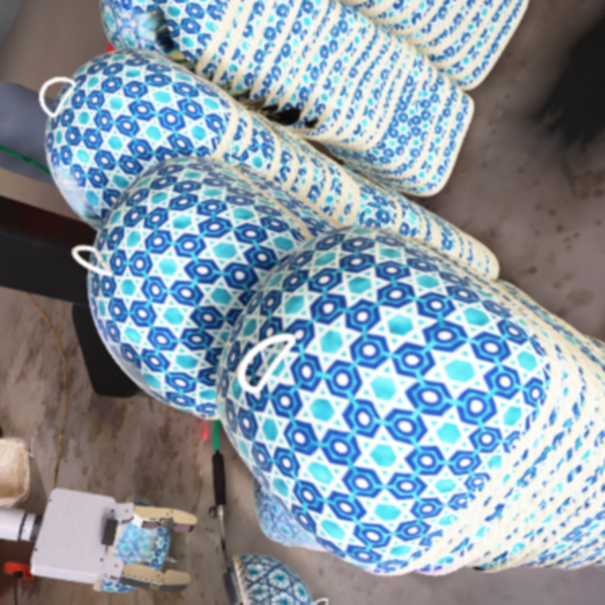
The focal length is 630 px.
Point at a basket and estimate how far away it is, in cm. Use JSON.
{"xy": [442, 378], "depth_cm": 36.9}
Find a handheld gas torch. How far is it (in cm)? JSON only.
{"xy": [218, 461], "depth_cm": 147.8}
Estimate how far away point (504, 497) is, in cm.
44.4
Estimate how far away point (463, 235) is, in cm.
102.2
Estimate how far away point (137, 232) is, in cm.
54.0
